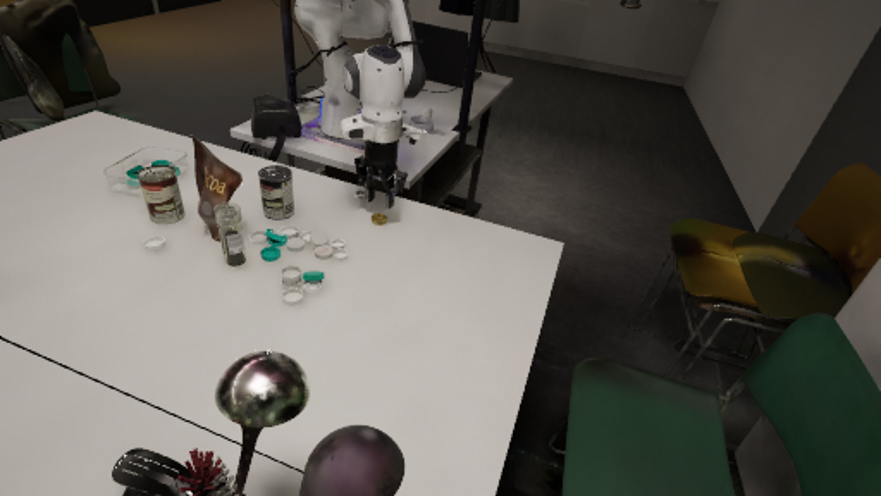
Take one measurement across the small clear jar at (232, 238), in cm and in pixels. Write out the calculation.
Physical size ≈ 13.5 cm
Edges: (225, 201), (238, 266)
Size in pixels = √((238 - 225)² + (266 - 201)²) = 66 px
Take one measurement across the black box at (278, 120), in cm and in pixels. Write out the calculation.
Physical size ≈ 15.1 cm
Edges: (253, 136), (295, 110)
Size in pixels = √((295 - 253)² + (136 - 110)²) = 49 px
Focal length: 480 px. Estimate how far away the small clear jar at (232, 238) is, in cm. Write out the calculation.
Depth = focal length × physical size / size in pixels = 480 × 13.5 / 66 = 98.2 cm
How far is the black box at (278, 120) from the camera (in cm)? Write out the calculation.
Depth = focal length × physical size / size in pixels = 480 × 15.1 / 49 = 147.9 cm
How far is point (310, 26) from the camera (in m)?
1.28
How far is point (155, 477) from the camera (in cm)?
54.5
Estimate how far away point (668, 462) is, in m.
1.05
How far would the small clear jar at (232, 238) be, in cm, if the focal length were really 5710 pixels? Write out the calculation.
Depth = focal length × physical size / size in pixels = 5710 × 13.5 / 66 = 1168.0 cm
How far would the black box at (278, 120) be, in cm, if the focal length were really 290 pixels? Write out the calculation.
Depth = focal length × physical size / size in pixels = 290 × 15.1 / 49 = 89.4 cm
